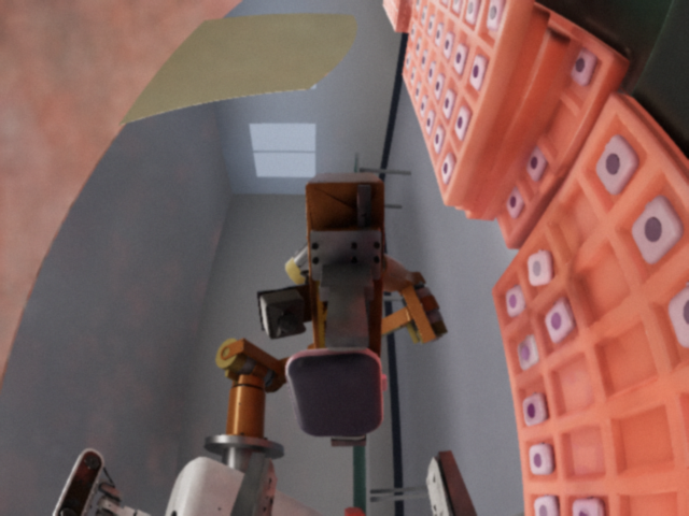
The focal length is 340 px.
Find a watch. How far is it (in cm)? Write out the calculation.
Location: (321, 396)
Edges: (289, 392), (382, 392)
Apparent span = 382 - 289 = 93 px
Actual span ≈ 3.7 cm
Depth = focal length × actual span / apparent span = 340 × 3.7 / 93 = 13.5 cm
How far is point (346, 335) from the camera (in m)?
0.120
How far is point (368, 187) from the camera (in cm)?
17.7
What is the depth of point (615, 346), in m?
0.217
